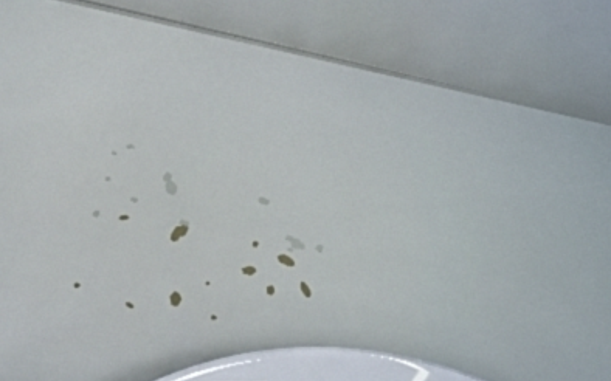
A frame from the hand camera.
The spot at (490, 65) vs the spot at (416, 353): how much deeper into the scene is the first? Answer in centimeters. Around 11.3 cm deeper.
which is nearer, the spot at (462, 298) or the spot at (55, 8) That would be the spot at (462, 298).
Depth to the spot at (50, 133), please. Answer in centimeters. Its depth is about 49.0 cm.
